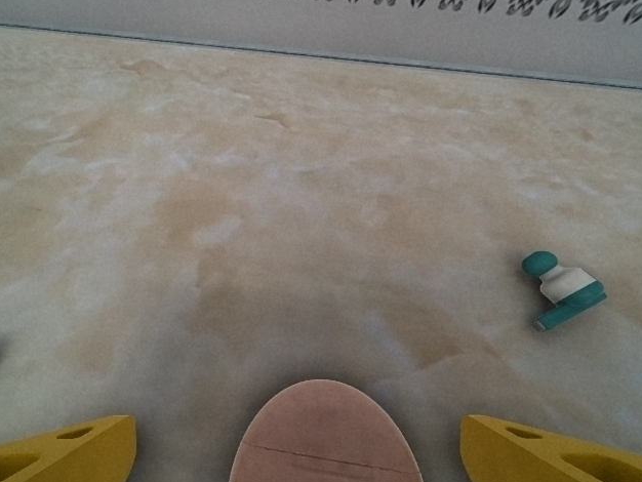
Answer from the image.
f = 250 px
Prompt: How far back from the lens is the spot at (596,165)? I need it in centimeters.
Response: 18.2 cm.

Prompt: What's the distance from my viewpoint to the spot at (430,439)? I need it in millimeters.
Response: 91 mm.

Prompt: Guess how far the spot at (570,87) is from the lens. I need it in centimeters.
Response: 24.4 cm.

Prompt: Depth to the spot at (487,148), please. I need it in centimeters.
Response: 18.2 cm.

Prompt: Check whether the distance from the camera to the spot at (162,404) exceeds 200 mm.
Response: Nope.

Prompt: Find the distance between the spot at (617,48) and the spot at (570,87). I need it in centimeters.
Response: 6.7 cm.

